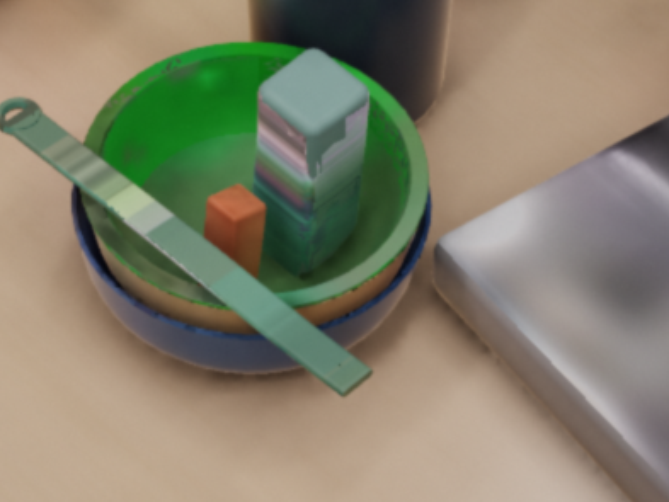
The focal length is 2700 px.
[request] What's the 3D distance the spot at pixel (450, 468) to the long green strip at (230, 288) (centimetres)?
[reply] 12.0 centimetres
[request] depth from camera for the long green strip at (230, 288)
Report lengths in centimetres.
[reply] 106.6 centimetres
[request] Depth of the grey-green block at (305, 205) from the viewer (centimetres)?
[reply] 110.2 centimetres
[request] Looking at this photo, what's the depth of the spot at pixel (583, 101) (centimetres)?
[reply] 123.4 centimetres
